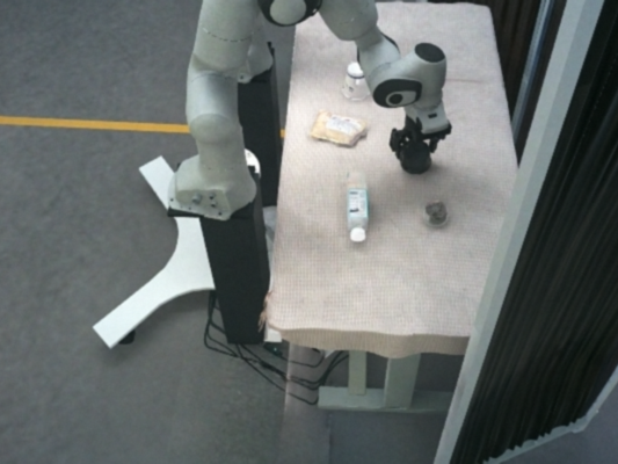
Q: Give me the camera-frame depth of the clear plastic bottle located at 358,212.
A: ~1.79 meters.
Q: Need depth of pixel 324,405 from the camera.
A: ~2.26 meters.
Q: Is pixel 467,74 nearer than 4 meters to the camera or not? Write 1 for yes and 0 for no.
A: 1
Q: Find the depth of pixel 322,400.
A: ~2.26 meters.
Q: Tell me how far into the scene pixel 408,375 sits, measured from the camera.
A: ~2.06 meters.
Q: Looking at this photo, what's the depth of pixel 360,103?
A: ~2.09 meters.
